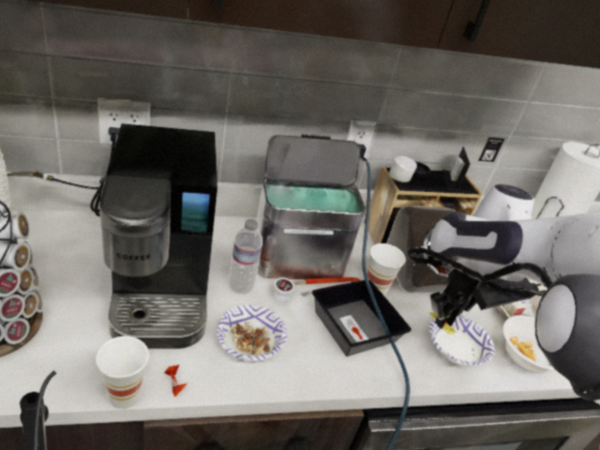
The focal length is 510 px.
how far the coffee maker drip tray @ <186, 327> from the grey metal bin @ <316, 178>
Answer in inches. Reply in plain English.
I'd say 18.5 inches.
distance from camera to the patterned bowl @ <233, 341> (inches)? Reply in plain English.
It's 42.7 inches away.
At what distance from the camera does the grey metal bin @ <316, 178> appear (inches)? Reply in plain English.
I'd say 49.1 inches.
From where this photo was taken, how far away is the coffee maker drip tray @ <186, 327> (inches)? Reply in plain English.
Close to 41.1 inches.
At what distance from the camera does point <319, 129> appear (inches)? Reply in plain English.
Looks like 52.8 inches.
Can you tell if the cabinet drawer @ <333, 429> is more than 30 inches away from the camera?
Yes
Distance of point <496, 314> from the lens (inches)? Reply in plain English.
Its depth is about 51.9 inches.
